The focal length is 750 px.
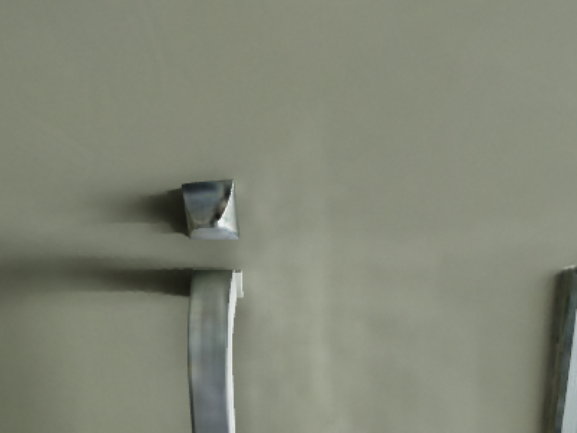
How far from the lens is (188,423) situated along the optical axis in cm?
20.5

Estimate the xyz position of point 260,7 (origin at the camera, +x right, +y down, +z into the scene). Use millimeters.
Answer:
(-6, -46, 167)

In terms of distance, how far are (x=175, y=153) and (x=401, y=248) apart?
0.061 metres

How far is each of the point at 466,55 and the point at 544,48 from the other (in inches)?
0.69

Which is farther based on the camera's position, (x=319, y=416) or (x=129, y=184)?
(x=319, y=416)

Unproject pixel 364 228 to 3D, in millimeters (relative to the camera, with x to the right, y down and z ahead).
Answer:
(19, 3, 185)

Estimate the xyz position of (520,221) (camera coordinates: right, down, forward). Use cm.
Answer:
(5.7, 0.1, 18.5)

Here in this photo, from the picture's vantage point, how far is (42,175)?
7.08 inches

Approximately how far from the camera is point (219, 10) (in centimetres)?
16.7

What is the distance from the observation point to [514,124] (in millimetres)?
176

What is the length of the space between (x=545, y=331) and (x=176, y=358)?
0.319 ft

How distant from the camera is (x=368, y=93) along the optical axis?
173 mm

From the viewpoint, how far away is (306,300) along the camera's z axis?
0.192 m

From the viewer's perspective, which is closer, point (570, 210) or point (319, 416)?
point (570, 210)

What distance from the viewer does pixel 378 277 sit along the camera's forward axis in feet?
0.624

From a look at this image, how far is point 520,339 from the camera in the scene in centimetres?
19.7

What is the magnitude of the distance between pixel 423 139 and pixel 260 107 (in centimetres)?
3.9

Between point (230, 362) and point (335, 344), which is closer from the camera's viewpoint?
point (230, 362)

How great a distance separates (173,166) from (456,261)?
0.074 metres

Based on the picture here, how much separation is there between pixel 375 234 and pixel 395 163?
0.061 ft

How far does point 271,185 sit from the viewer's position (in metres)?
0.181
